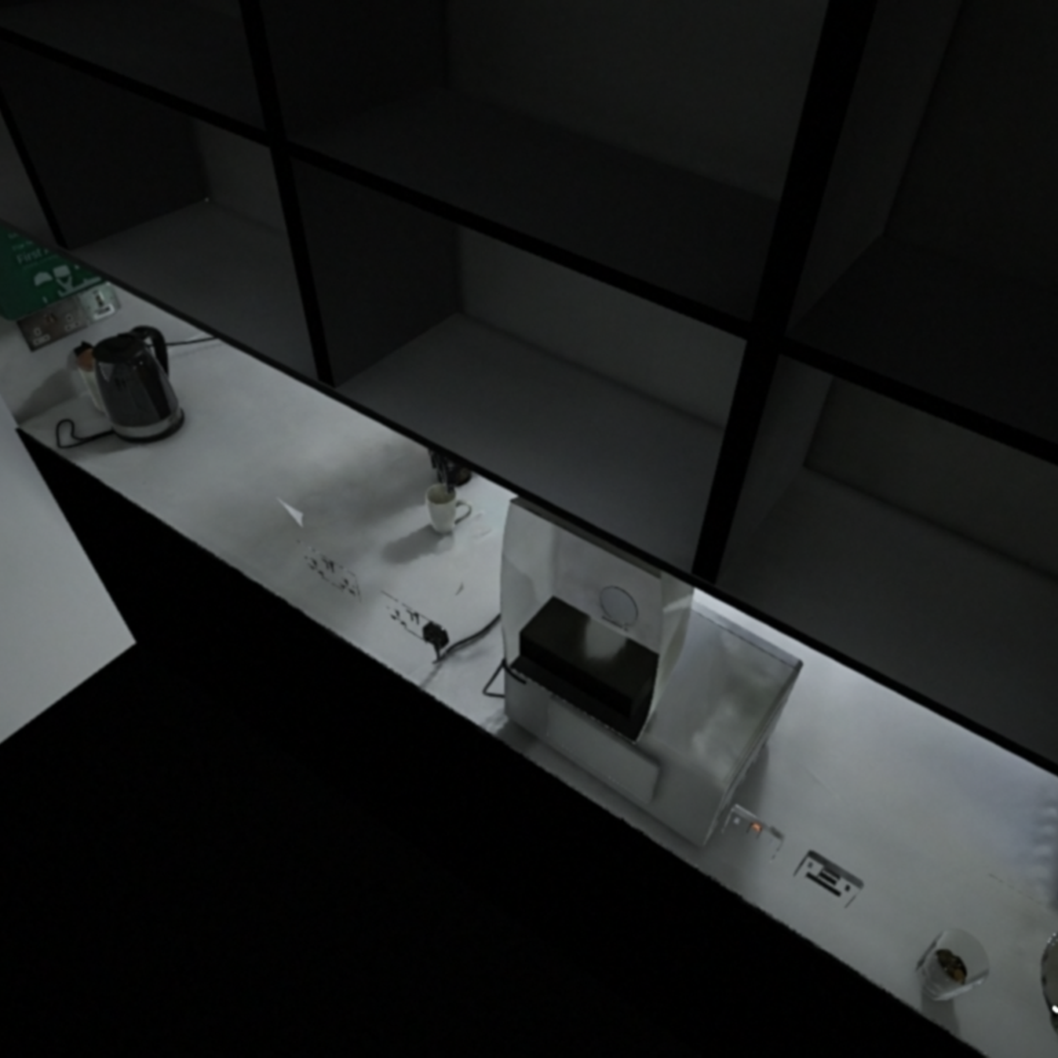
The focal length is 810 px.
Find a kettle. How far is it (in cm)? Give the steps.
Pixel: (123, 361)
Edge pixels: (124, 332), (147, 436)
Apparent span = sqrt((147 - 124)^2 + (436 - 332)^2) = 107 px
Actual span ≈ 24.9 cm
Depth = focal length * actual span / apparent span = 810 * 24.9 / 107 = 188.5 cm
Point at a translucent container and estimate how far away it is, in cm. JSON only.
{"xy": [980, 970], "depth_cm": 122.9}
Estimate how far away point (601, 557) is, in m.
1.249
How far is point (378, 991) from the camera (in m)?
2.008
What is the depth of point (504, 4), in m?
0.948
